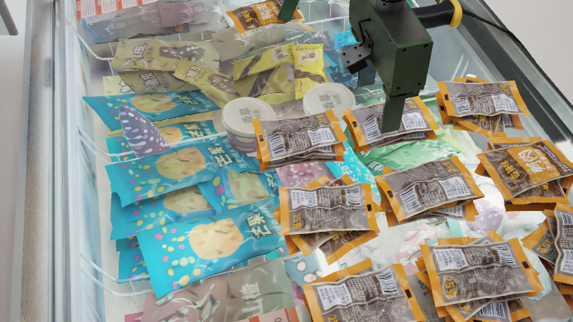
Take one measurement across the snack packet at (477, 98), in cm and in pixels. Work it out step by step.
Real size ≈ 11.4 cm
Opposite edges: (443, 99), (522, 98)
Size in pixels = √((522 - 443)² + (99 - 98)²) = 79 px
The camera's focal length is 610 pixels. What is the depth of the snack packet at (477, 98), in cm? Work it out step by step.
Depth = focal length · real size / size in pixels = 610 · 11.4 / 79 = 88.0 cm
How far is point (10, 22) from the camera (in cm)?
233.3
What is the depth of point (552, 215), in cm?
73.7
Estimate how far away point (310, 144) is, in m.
0.808
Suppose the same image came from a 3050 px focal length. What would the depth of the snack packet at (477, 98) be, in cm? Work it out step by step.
Depth = focal length · real size / size in pixels = 3050 · 11.4 / 79 = 440.1 cm
